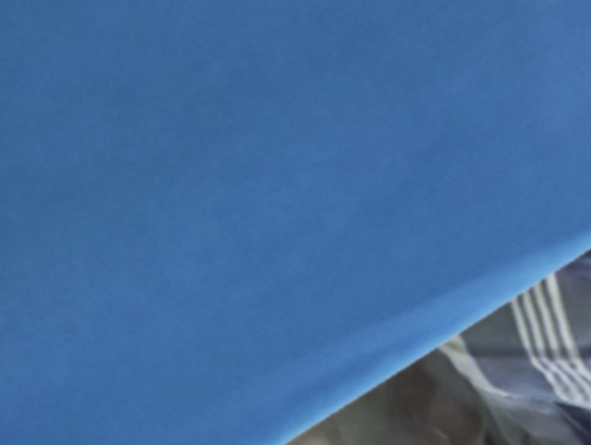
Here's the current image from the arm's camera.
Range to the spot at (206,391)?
32.0 cm

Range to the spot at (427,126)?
32.4 cm

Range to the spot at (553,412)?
88.7 cm

